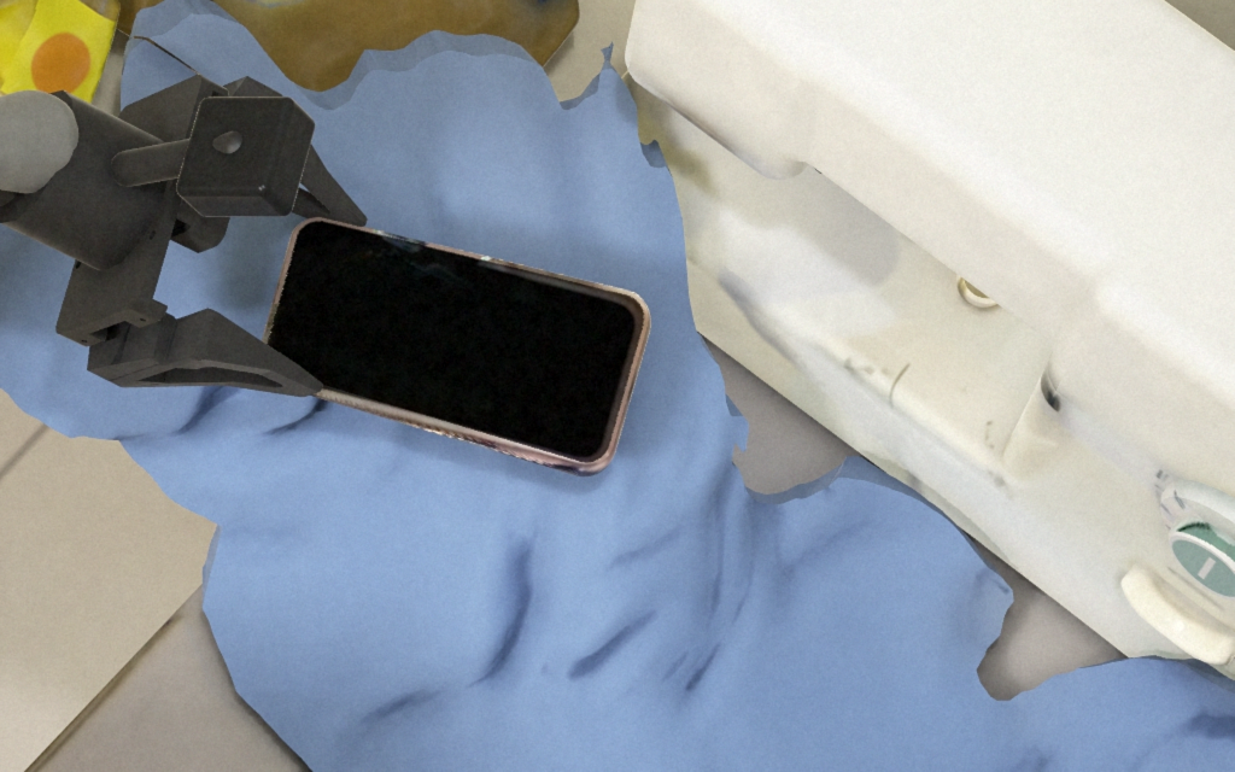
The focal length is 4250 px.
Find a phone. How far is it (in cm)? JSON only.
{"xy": [572, 392], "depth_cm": 171.0}
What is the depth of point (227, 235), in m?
1.784
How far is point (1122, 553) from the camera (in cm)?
176.1
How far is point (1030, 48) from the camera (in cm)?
162.5
